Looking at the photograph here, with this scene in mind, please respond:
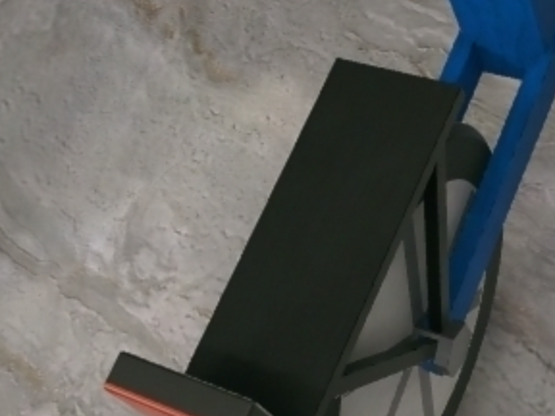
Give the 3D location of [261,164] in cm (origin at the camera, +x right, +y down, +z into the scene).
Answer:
(-0.6, -1.6, 44.7)

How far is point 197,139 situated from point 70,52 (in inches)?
3.18

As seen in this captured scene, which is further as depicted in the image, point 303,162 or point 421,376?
point 421,376

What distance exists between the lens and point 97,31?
1.654 ft

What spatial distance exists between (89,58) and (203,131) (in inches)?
2.76

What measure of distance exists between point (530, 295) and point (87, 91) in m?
0.21

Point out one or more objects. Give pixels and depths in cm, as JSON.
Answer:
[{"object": "bike", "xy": [401, 320], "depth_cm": 31.4}]

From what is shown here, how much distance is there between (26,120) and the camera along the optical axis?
0.50 meters

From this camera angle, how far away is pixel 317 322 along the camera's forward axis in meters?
0.27

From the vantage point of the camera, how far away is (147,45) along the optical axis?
1.613 ft

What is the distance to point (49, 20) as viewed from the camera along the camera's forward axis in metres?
0.52

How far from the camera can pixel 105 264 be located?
451 mm

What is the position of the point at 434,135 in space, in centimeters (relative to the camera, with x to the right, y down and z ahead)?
(3.6, -1.7, 27.7)

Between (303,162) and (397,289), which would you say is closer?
(303,162)

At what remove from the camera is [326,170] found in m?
0.28

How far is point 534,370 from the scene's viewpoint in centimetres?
37.7

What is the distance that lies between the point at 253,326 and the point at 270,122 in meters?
0.19
